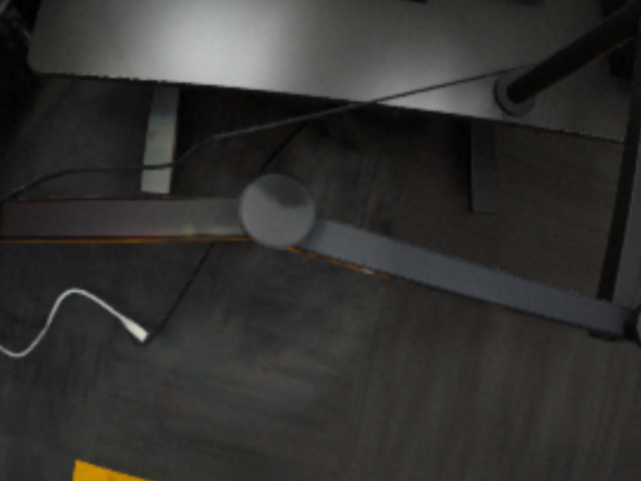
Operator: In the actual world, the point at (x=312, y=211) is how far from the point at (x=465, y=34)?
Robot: 543 millimetres
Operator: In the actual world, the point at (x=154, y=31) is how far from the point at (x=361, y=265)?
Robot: 460 millimetres
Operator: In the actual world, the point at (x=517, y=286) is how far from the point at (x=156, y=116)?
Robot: 1113 millimetres
